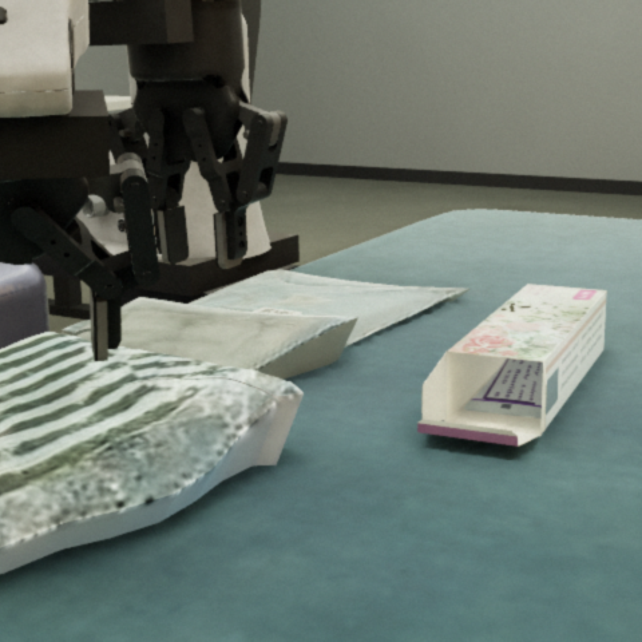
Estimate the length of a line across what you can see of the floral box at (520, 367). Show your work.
True size ≈ 7.1 cm
Edges: (470, 331), (565, 400)
Size in pixels = √((565 - 470)² + (400 - 331)²) = 117 px
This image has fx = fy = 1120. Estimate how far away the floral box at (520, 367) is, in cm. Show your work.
Depth = focal length × true size / size in pixels = 1120 × 7.1 / 117 = 68.0 cm
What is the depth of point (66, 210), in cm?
50.4
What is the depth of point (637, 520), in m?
0.525
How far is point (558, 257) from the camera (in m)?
1.113
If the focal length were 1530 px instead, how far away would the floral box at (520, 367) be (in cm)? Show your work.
Depth = focal length × true size / size in pixels = 1530 × 7.1 / 117 = 92.8 cm
